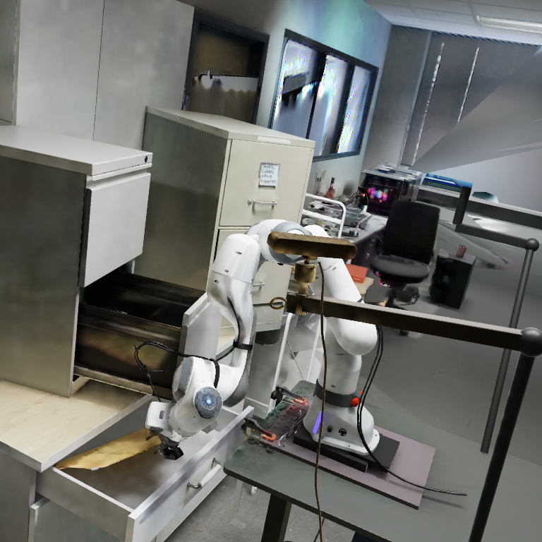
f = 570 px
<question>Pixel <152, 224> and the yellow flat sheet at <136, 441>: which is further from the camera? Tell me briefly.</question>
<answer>Pixel <152, 224> is more distant.</answer>
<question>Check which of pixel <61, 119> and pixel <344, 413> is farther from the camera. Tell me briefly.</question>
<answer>Pixel <61, 119>, I'd say.</answer>
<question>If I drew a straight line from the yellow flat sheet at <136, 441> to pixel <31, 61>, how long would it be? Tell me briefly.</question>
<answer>I get 124 cm.</answer>
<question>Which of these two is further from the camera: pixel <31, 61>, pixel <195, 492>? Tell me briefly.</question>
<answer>Pixel <31, 61> lies farther out.</answer>
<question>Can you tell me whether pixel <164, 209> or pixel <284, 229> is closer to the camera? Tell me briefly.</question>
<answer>Pixel <284, 229> is nearer.</answer>
